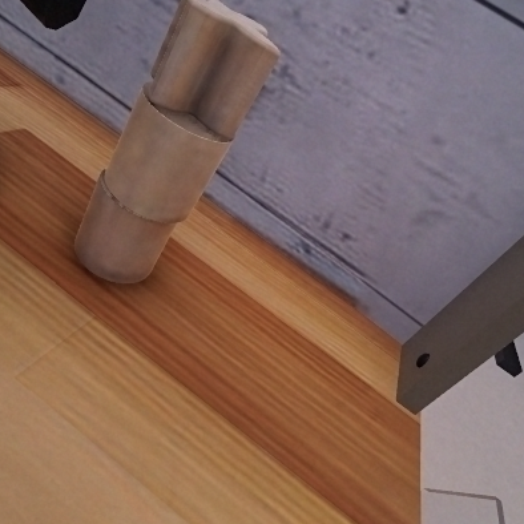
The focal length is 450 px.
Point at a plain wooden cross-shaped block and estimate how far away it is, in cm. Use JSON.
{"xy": [217, 52], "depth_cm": 11.1}
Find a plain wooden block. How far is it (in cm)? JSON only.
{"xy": [129, 256], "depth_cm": 14.0}
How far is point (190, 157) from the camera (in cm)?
11.9
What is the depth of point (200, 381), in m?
0.13
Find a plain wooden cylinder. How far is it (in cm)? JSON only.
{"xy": [177, 166], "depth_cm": 12.0}
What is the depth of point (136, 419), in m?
0.12
